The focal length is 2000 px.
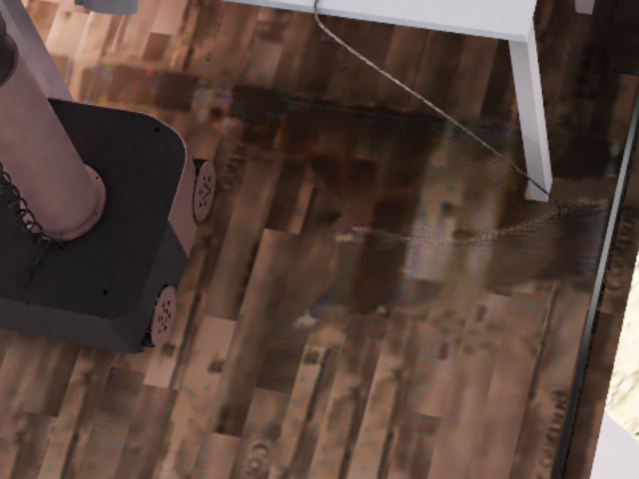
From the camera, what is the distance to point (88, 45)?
485.2 cm

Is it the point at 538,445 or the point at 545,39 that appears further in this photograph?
the point at 545,39

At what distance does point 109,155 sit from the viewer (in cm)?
440.3

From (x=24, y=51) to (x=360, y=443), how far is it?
1.145 m

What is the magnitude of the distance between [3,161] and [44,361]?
616mm

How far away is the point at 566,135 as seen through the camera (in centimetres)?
453.2

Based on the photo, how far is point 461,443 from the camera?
4246 millimetres

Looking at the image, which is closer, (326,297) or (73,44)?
(326,297)

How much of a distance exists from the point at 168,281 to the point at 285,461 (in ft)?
1.544

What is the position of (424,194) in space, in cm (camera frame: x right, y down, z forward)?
(23.6, -10.1, 452.4)

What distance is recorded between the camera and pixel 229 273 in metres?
4.515

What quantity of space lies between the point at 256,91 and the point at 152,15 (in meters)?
0.354

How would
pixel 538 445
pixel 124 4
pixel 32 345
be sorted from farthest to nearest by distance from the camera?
pixel 32 345
pixel 538 445
pixel 124 4

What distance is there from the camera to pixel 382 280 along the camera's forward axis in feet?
14.587

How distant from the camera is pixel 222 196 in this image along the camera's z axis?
15.113 ft

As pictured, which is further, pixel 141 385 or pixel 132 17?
pixel 132 17

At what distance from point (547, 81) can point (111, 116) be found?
1005 mm

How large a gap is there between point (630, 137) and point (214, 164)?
960 mm

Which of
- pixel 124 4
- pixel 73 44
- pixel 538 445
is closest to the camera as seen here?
pixel 124 4

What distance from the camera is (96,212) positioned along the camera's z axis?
170.50 inches

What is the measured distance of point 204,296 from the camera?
4500 millimetres

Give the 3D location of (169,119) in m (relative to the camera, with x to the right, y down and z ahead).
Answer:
(-0.354, -0.285, 4.722)

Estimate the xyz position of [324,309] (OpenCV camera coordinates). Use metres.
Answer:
(0.010, 0.155, 4.438)
